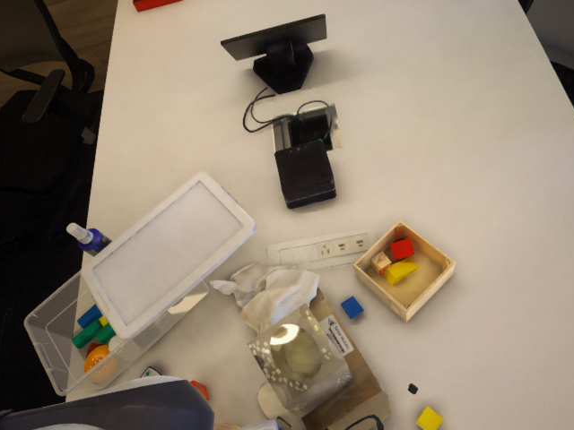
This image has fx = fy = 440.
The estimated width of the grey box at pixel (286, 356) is 4.3 inches.
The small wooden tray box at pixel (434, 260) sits 33.6 inches from the camera.
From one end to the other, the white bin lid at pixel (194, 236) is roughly 13.2 inches.
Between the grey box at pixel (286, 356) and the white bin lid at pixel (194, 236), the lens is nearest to the grey box.
